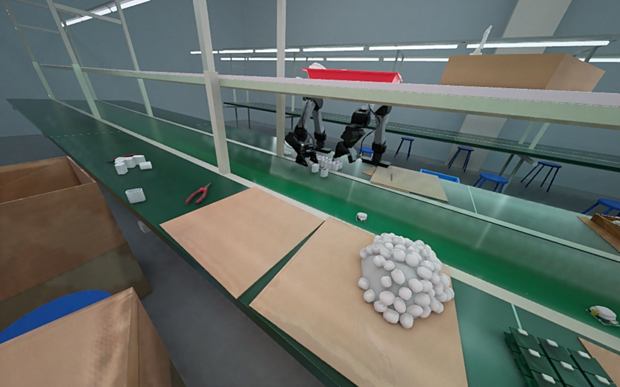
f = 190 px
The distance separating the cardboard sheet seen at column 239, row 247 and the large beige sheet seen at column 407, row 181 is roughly 96.9 cm.
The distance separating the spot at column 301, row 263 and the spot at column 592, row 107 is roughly 64.6 cm.
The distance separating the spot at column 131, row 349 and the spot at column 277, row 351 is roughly 83.2 cm.
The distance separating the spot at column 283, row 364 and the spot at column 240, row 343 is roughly 24.7 cm.
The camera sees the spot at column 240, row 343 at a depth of 97.3 cm.
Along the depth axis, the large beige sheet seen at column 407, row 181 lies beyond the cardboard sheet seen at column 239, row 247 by 54.8 cm.
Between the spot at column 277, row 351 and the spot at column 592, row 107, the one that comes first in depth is the spot at column 592, row 107.
